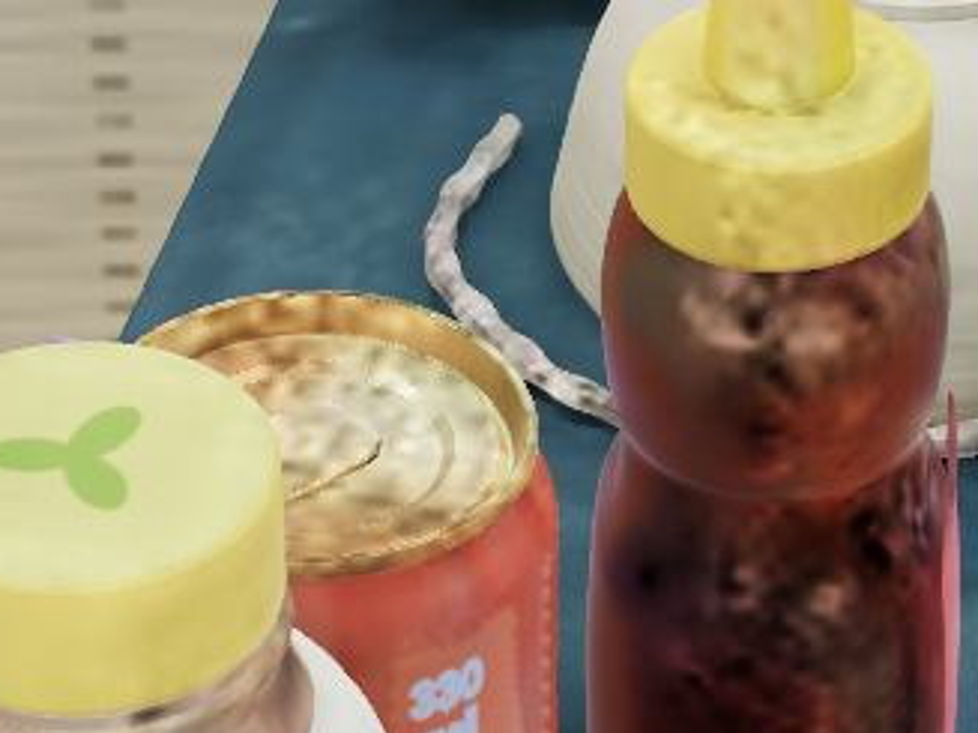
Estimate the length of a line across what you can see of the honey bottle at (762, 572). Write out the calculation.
Physical size ~ 5.0 cm
Edge pixels: (589, 570), (959, 575)
Apparent size = sqrt((959 - 589)**2 + (575 - 570)**2) = 370 px
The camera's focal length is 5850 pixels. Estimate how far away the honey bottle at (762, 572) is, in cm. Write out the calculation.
Depth = focal length * physical size / apparent size = 5850 * 5.0 / 370 = 79.1 cm
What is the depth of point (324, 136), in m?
0.99
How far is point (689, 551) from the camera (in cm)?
78.1
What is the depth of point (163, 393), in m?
0.58
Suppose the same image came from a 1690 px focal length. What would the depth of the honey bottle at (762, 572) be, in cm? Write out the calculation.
Depth = focal length * physical size / apparent size = 1690 * 5.0 / 370 = 22.8 cm
